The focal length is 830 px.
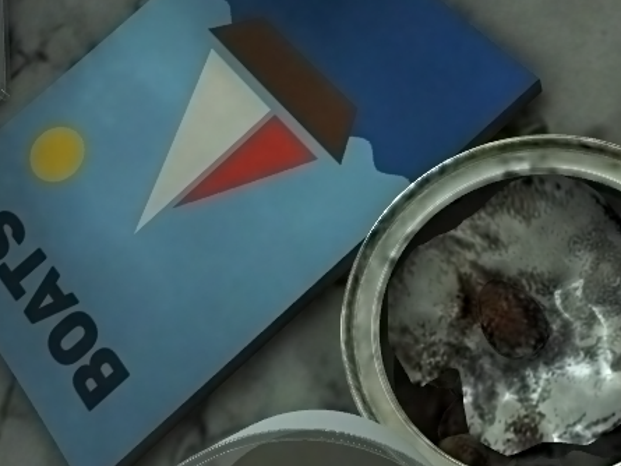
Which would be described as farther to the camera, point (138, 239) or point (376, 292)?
point (138, 239)

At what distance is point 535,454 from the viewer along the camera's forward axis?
0.197 meters

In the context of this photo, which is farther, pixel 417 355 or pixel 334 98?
pixel 334 98

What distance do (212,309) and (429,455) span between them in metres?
0.113

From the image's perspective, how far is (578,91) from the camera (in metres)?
0.261

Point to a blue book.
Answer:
[120,208]

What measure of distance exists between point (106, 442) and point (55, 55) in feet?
0.562

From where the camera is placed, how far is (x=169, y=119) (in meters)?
0.298

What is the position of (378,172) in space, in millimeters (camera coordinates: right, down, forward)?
(22, -19, 266)

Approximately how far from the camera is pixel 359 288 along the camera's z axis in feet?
0.635

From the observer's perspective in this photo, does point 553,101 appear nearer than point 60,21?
Yes

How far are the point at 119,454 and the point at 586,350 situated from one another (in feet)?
0.484

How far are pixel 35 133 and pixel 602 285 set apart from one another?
20.9 cm

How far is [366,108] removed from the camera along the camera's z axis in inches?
10.87

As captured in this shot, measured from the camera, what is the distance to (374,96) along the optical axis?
0.277 meters

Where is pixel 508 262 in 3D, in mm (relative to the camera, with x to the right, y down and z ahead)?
(49, 7, 202)

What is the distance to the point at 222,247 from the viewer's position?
275 millimetres

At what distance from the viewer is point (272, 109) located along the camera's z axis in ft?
0.944
